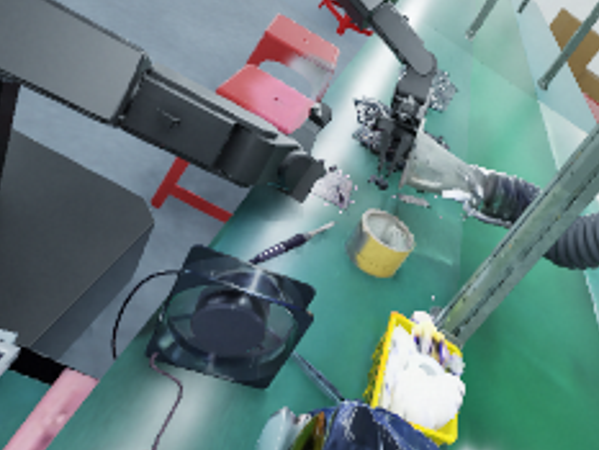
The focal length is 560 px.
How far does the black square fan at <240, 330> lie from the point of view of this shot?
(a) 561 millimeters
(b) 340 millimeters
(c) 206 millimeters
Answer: a
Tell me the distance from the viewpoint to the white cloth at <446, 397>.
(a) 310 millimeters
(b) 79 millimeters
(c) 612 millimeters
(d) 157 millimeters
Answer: c
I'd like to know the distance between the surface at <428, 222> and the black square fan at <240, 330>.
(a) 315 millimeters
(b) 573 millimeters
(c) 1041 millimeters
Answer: b
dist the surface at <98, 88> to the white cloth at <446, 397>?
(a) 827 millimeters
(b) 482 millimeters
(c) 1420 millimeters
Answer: b
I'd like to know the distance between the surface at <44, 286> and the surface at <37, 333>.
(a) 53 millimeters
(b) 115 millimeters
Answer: b
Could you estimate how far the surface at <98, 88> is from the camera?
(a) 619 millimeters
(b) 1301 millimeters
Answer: a
